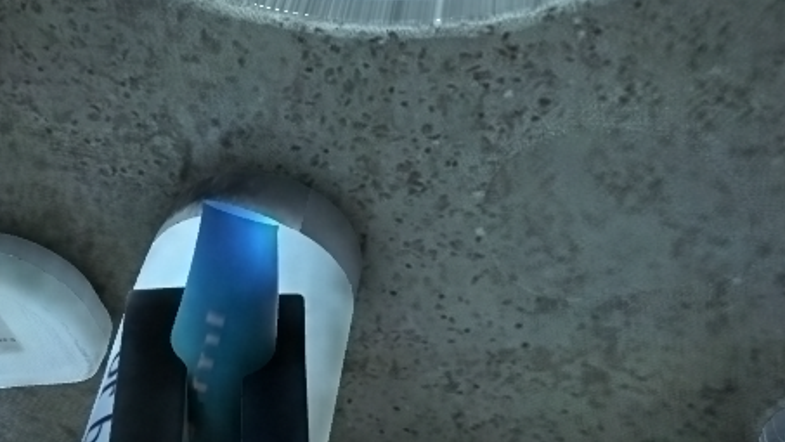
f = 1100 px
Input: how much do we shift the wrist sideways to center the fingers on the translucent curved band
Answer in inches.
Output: right: 7.7
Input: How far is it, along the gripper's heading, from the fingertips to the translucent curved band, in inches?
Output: 6.0
